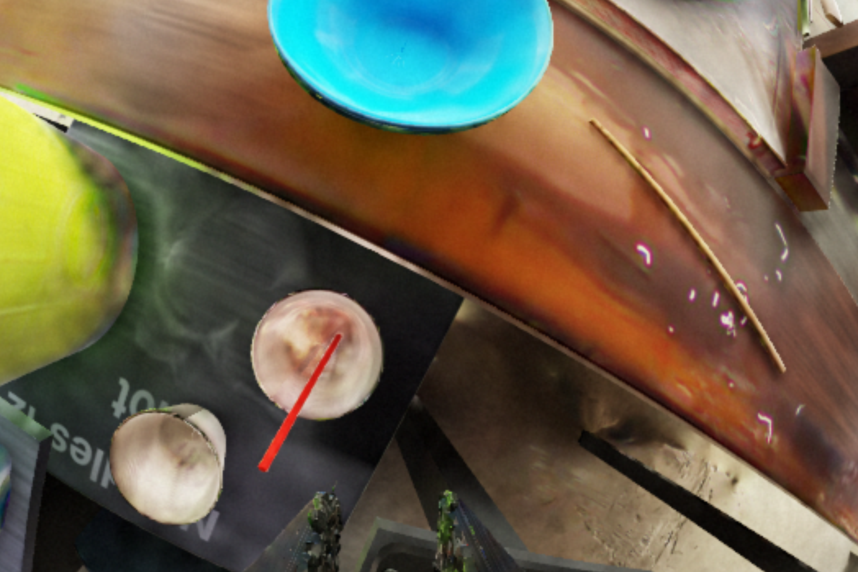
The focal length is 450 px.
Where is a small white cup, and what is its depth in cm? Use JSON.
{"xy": [184, 476], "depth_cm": 36.6}
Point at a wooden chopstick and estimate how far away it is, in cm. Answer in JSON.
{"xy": [637, 166], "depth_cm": 21.9}
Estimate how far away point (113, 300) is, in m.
0.312
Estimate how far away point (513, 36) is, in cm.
16.9
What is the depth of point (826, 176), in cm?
20.3
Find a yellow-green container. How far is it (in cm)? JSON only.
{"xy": [49, 245], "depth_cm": 20.2}
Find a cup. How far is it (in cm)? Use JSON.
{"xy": [315, 346], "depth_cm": 36.9}
